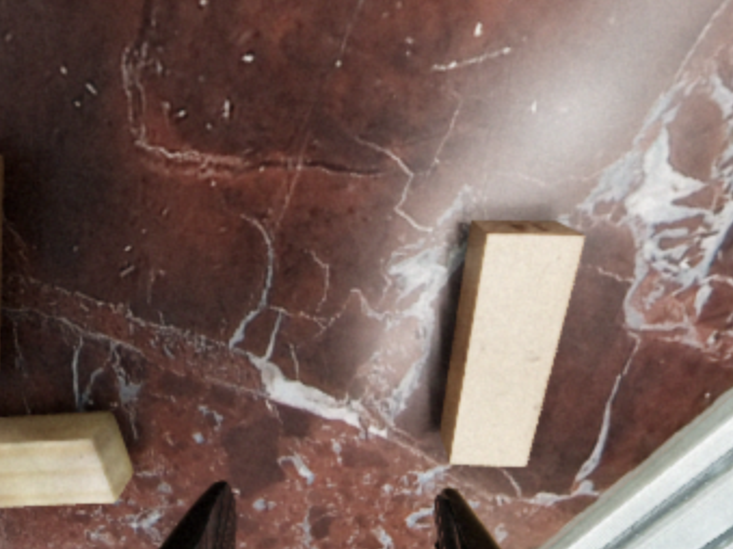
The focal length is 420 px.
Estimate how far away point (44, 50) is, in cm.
10.6
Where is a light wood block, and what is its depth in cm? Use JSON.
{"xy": [40, 452], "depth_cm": 13.8}
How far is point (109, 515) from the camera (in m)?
0.169
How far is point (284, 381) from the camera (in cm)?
14.1
